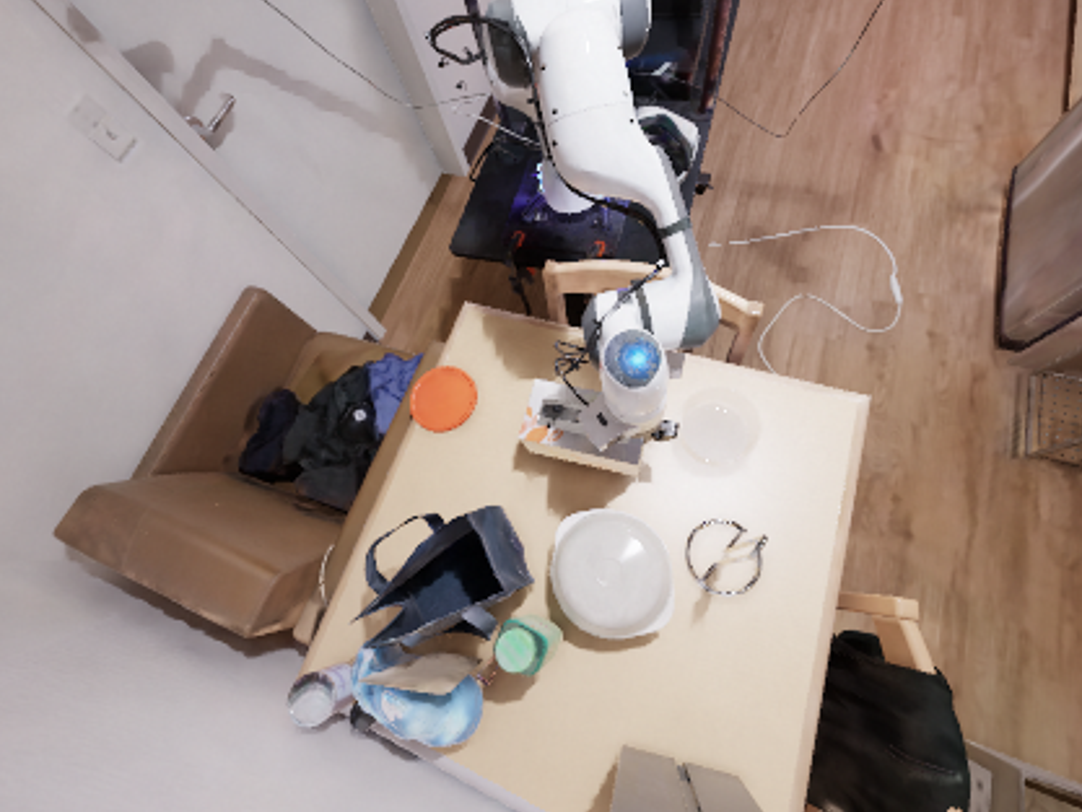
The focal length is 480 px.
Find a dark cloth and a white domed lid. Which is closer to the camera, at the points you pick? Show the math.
Dark cloth: pixel (271, 439), depth ≈ 139.1 cm
White domed lid: pixel (613, 585), depth ≈ 76.9 cm
Depths: 76.9 < 139.1
Closer to the camera: white domed lid
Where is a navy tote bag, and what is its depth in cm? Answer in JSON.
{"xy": [476, 566], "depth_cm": 95.9}
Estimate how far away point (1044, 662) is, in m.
1.365
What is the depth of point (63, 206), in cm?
101.4
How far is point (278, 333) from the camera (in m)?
1.536
